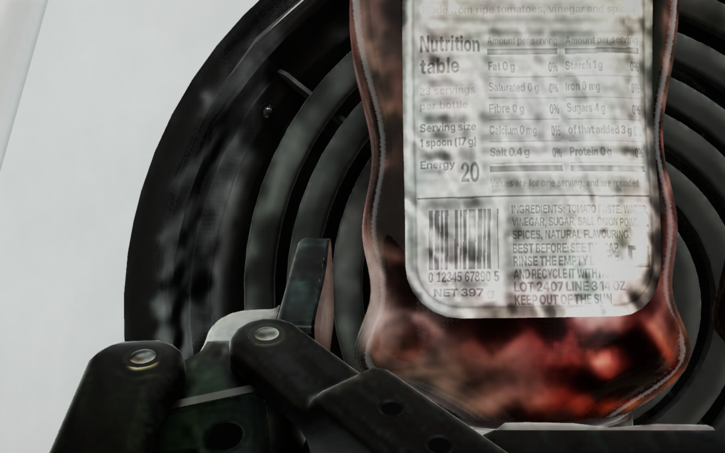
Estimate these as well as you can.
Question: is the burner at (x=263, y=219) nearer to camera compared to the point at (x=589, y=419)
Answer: no

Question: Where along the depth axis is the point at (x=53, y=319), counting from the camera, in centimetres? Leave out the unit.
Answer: 20.7

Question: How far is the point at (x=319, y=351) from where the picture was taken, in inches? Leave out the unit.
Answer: 4.3

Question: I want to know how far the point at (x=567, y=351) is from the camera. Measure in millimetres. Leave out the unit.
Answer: 149

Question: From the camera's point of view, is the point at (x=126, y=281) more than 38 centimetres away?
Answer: no

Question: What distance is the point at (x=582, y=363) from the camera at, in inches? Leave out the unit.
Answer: 5.9

